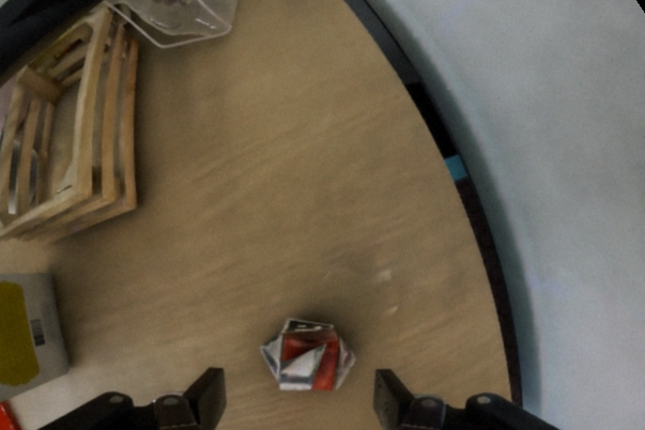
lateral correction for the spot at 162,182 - 9.6 centimetres left.
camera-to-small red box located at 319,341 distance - 13.9 centimetres.
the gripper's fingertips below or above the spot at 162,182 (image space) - Below.
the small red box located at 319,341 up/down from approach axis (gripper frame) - 2.0 centimetres up.
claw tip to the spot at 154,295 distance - 11.4 centimetres.
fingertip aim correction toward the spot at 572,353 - 23.5 centimetres right; 2.5 centimetres down.
